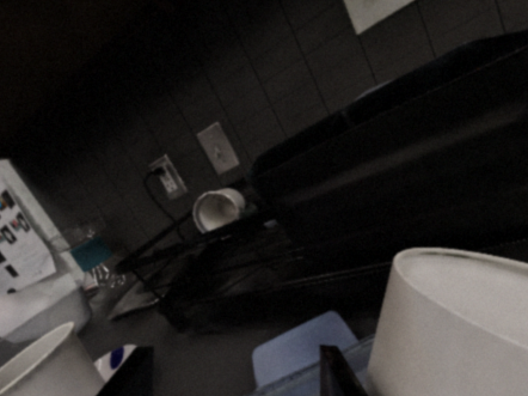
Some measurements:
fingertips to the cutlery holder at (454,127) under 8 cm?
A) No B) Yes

A

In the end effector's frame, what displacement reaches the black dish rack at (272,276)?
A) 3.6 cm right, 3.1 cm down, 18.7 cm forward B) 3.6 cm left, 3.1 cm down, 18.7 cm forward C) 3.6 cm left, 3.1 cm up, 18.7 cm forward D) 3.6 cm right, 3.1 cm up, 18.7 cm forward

A

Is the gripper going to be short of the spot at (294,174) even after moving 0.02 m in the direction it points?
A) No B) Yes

B

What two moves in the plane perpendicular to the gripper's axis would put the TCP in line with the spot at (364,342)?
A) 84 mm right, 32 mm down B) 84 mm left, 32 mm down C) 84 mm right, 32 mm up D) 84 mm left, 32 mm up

A

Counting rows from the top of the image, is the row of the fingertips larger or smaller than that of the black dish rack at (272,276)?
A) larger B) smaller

A

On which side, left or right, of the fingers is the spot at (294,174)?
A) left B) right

B

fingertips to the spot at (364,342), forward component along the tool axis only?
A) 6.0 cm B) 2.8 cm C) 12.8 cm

A

